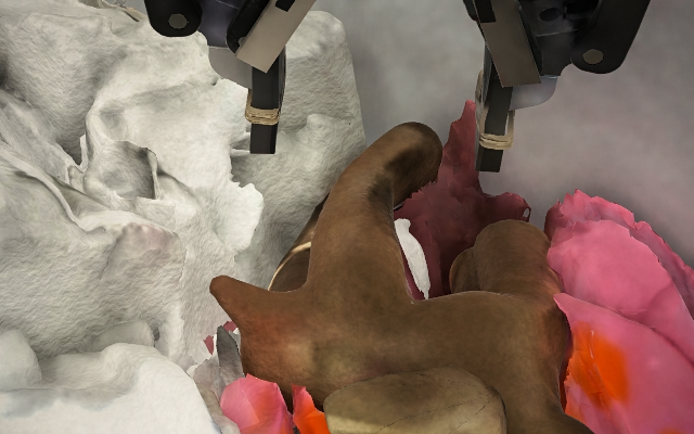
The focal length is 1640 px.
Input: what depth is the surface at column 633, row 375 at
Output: 50.7 centimeters
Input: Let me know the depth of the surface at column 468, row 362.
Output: 47.8 centimeters
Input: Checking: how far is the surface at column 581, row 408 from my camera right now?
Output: 50.1 centimeters
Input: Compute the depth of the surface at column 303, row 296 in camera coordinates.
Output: 50.2 centimeters
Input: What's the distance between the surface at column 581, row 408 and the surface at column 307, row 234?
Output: 11.6 centimeters
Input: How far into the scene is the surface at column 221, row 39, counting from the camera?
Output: 44.0 centimeters
